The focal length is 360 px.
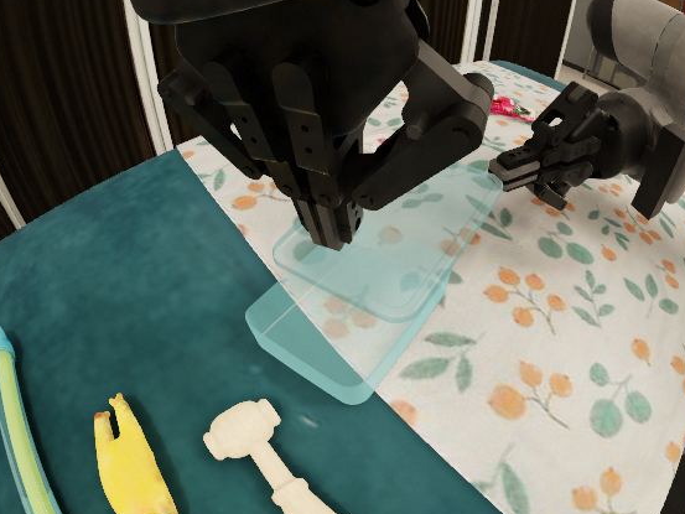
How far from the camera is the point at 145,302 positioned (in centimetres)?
29.2

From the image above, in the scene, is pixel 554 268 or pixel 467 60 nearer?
pixel 554 268

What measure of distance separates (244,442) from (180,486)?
6.5cm

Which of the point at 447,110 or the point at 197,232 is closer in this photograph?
the point at 447,110

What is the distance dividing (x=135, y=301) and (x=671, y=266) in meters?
0.611

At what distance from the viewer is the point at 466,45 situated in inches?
40.41

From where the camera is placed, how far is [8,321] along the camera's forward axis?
26.3 cm

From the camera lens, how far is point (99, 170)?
28.06 inches

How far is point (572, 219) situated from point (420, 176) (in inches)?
14.74

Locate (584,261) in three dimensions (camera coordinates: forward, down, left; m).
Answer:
(0.322, 0.008, -0.260)

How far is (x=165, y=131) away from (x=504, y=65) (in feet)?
3.187

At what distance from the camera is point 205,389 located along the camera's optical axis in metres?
0.239

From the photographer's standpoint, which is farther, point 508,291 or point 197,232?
point 197,232

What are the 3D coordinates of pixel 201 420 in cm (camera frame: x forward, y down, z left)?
(22.2, 11.6, 10.1)

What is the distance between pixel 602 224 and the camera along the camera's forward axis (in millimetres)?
366

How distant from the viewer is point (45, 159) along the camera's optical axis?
62.9 centimetres

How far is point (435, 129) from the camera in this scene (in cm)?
8.5
